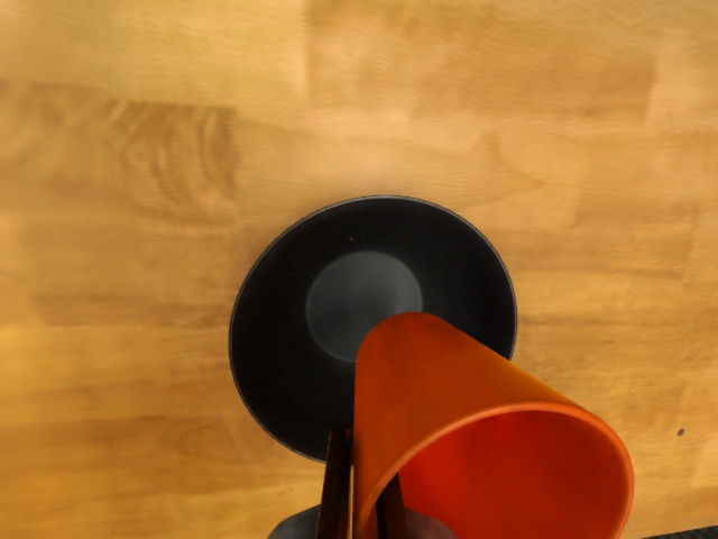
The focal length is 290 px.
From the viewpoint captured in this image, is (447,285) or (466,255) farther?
(447,285)

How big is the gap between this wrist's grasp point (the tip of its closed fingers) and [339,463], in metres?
0.02

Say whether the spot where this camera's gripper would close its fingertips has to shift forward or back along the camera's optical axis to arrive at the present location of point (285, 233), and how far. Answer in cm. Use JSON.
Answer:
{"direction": "forward", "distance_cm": 4.8}

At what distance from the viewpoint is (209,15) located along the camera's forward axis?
0.580 ft

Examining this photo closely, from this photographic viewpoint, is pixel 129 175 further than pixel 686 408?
No

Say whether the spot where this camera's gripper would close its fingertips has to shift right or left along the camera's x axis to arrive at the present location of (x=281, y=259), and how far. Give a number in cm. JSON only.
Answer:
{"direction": "left", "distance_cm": 5.0}

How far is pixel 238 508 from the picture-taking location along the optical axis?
25.9 centimetres

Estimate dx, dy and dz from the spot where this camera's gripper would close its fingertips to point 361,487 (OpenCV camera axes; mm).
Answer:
(0, -9, -26)

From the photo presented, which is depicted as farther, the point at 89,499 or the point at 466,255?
the point at 89,499

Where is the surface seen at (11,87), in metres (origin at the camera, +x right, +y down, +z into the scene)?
(-0.205, -0.108, 0.170)

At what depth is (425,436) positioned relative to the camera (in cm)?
6.5

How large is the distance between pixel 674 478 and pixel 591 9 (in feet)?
1.62

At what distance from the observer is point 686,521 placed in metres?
0.36

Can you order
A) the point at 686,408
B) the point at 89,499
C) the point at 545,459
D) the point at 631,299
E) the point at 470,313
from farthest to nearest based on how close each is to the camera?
the point at 686,408 > the point at 631,299 > the point at 89,499 > the point at 470,313 > the point at 545,459

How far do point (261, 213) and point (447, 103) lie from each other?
0.15m

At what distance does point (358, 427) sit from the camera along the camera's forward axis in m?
0.10

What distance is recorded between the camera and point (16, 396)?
0.688ft

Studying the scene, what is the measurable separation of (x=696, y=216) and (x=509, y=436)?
30.5 cm

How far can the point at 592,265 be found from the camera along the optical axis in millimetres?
257

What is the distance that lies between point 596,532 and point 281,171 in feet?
0.74

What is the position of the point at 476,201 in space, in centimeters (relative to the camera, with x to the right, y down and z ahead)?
(9.2, -5.4, 22.8)

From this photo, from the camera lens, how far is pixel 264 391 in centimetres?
18.3

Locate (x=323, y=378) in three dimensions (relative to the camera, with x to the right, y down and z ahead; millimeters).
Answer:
(-27, 85, 224)

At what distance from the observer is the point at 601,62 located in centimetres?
21.8

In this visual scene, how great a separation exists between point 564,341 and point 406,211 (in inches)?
8.46

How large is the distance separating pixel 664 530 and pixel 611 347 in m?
0.29

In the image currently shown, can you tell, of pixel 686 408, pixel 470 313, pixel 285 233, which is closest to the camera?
pixel 285 233
